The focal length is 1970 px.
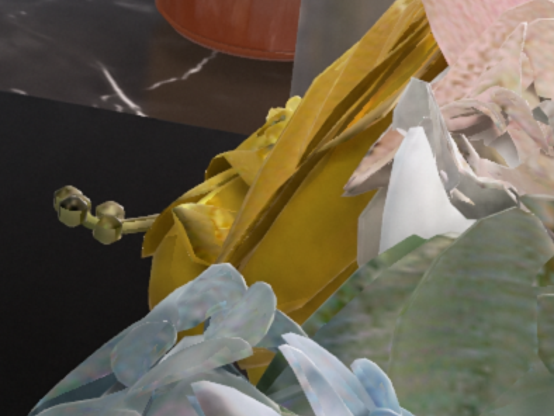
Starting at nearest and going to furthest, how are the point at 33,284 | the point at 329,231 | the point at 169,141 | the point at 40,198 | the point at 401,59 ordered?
the point at 329,231 → the point at 401,59 → the point at 33,284 → the point at 40,198 → the point at 169,141

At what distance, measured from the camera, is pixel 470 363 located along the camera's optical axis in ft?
0.88

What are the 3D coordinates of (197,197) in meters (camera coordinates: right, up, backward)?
(-0.017, 0.002, -0.412)

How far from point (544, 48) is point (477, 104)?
26 millimetres

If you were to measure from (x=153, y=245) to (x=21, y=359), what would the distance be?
54 mm

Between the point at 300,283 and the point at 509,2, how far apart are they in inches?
2.62

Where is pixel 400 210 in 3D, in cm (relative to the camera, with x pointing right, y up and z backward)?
(1.8, 0.0, -29.5)

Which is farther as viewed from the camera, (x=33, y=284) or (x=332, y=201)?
(x=33, y=284)

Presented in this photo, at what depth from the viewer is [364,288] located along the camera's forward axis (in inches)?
11.11

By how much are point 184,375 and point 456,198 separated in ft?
0.25

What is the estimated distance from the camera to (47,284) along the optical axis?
1.553 feet

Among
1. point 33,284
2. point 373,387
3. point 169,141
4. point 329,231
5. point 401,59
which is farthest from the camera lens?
point 169,141

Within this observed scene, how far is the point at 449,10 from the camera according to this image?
1.181 ft

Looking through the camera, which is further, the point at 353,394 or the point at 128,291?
the point at 128,291

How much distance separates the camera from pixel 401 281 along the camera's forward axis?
28.4cm

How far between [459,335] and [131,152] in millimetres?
289

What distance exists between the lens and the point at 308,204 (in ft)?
1.23

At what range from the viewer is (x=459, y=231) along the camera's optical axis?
11.69 inches

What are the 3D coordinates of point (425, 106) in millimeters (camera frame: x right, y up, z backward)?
(23, 16, -305)

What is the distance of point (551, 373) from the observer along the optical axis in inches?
10.56

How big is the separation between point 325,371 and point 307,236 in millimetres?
147

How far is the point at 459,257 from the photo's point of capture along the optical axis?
0.932 ft

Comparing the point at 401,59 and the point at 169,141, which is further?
the point at 169,141
